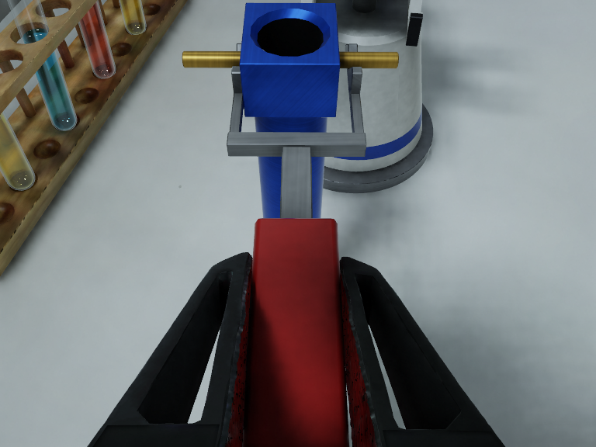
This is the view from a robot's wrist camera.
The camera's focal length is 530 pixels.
Which ways, and how much each, should the gripper shift so its fingertips land on the blue tube holder @ 291,41? Answer in a sentence.

The move that takes the tool tip to the blue tube holder @ 291,41, in its own frame, is 0.2 cm left, 3.7 cm up and 7.9 cm forward.

The test tube @ 53,75: still ahead of the fingertips after they advance 50 cm in the direction they face? Write 1 for yes and 0 for no.

0

What's the sideways correction so the jaws line up with the test tube @ 53,75? Answer in a sentence.

The side offset from the fingertips to the test tube @ 53,75 works out to 15.9 cm left.

